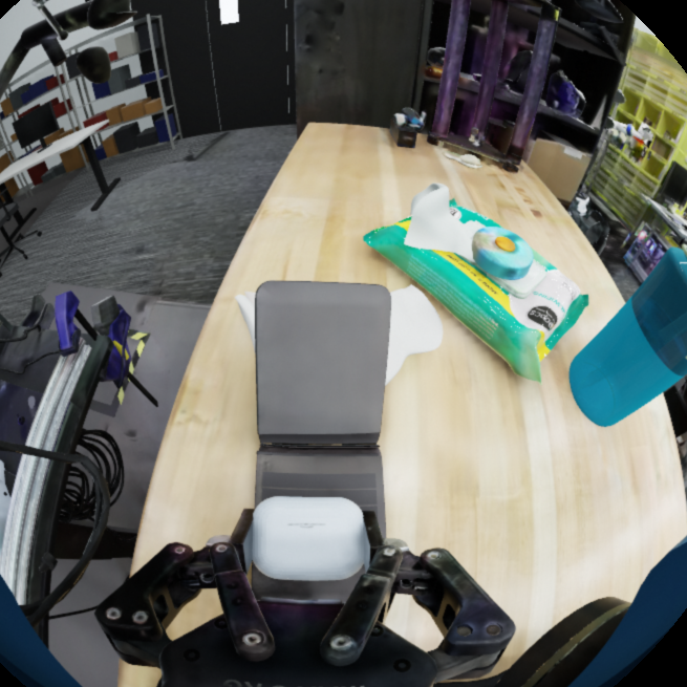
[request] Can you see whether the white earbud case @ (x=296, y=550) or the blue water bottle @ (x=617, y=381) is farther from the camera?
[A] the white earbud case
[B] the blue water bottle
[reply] [B] the blue water bottle
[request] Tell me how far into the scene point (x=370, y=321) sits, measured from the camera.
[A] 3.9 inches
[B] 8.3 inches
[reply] [B] 8.3 inches
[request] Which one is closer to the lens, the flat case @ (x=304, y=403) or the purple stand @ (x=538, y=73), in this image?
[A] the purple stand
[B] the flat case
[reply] [B] the flat case
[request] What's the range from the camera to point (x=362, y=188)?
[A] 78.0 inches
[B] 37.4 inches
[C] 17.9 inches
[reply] [C] 17.9 inches
